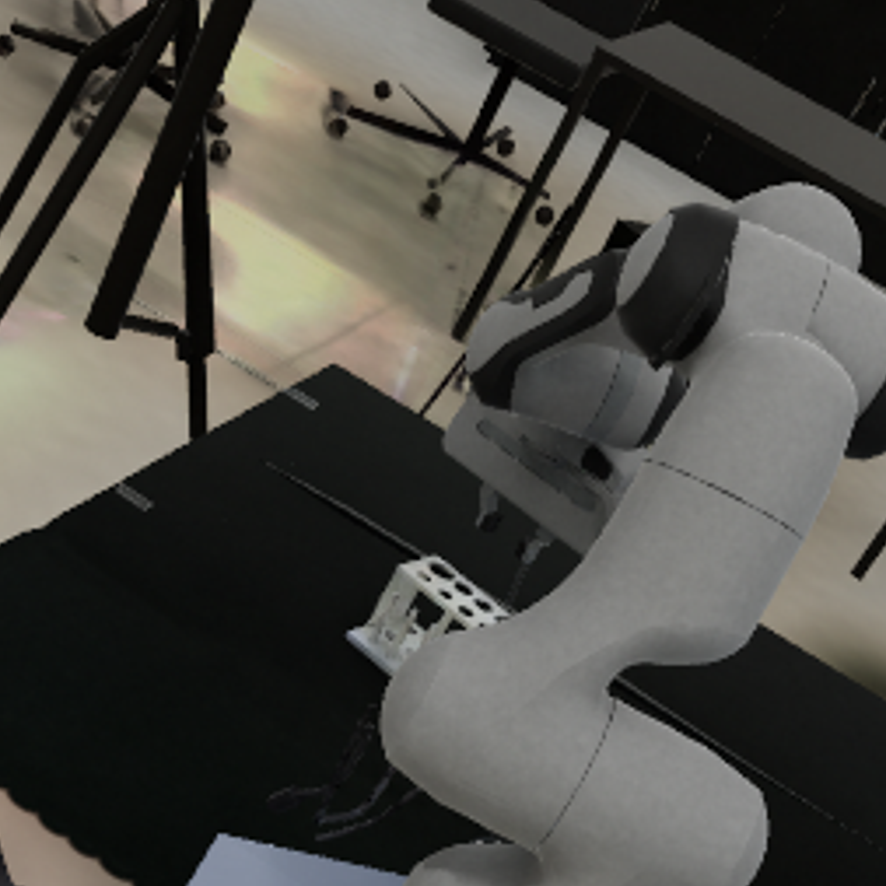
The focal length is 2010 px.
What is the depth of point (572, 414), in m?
1.68
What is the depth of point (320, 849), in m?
1.75
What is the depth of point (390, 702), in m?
1.26
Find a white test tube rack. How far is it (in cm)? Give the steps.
Position in the image: (400, 632)
Edges: (385, 668), (461, 576)
Apparent span = sqrt((461 - 385)^2 + (668 - 576)^2) = 119 px
True span ≈ 12.5 cm
Depth = focal length * true span / apparent span = 2010 * 12.5 / 119 = 211.1 cm
